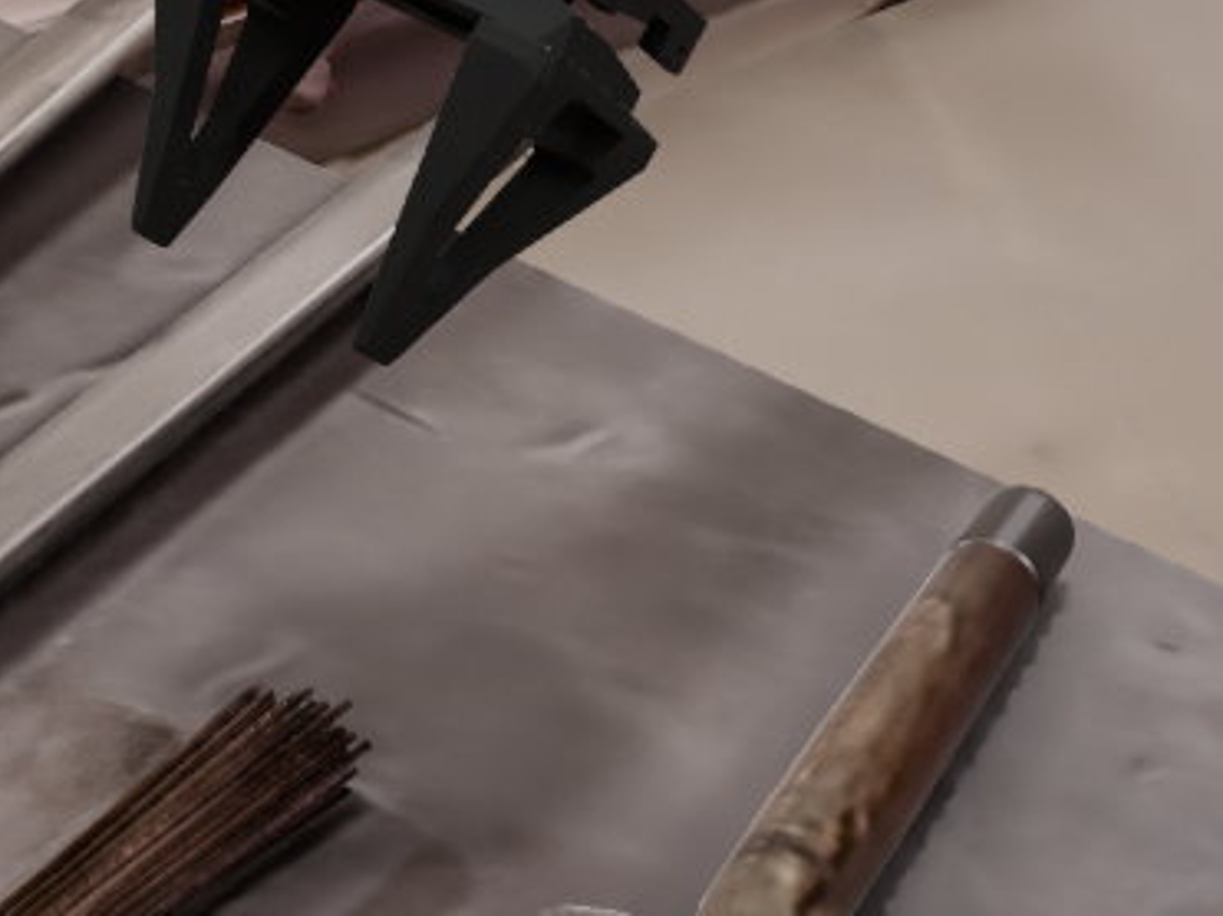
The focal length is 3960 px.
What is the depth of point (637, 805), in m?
0.951
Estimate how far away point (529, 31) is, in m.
0.825
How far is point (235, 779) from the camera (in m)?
0.915
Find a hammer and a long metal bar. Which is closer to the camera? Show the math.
Hammer: pixel (911, 733), depth ~ 93.8 cm
Long metal bar: pixel (199, 364), depth ~ 111.6 cm
Depths: 93.8 < 111.6
Closer to the camera: hammer
